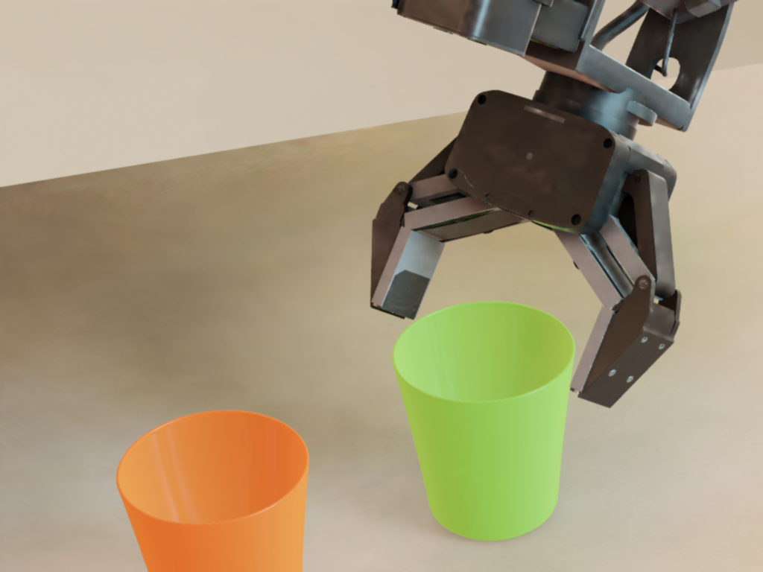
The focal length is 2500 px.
Could you tell me the width of the green plastic cup located at <492, 368>? Approximately 2.7in.
Estimate how far from the lens the orange plastic cup located at <232, 485> is. Approximately 42.0in.
How long is the green plastic cup located at <492, 368> please? Approximately 4.1in.
From this vantage point, how far off is the green plastic cup located at <492, 368>? Approximately 44.1in.
